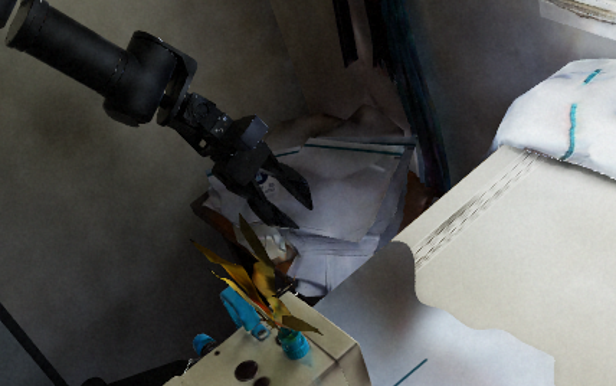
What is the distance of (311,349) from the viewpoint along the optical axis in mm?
596

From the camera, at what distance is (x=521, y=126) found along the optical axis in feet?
3.377

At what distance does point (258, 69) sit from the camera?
1.691 meters

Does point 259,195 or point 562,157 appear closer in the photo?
point 562,157

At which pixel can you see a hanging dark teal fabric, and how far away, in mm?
[389,32], 1308 mm

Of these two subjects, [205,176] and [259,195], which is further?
[205,176]

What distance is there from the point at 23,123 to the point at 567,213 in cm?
91.1

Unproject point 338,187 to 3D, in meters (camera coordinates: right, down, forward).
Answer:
(0.052, -0.008, 1.458)

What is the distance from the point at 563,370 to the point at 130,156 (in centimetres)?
99.7

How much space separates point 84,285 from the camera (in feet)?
5.319

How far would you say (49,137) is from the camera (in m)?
1.460

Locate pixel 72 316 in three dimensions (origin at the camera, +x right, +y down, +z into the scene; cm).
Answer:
(-45.7, 23.9, 163.1)

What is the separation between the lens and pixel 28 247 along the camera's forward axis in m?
1.512

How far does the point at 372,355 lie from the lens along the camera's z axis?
85.7 centimetres

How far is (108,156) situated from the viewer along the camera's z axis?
154.9 centimetres

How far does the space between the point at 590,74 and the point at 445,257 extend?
0.301m

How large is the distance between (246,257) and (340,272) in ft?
1.422
